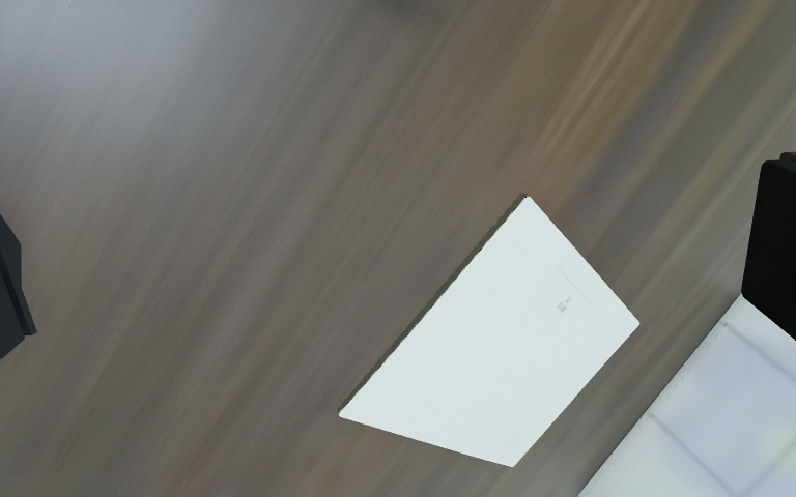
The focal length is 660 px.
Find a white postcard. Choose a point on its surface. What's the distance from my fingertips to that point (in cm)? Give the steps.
Where the fingertips would meet: at (386, 244), depth ≈ 8.7 cm
White postcard: at (448, 397), depth ≈ 24.5 cm
Ahead = object depth - fingertip depth = 24.5 - 8.7 = 15.8 cm
Right of the fingertips ≈ 2.0 cm
Down from the fingertips ≈ 5.6 cm
Distance = √(ahead² + right² + down²) = √(15.8² + 2.0² + 5.6²) = 16.9 cm
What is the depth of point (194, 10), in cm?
12.0
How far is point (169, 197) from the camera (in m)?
0.137
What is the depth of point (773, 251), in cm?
8.2
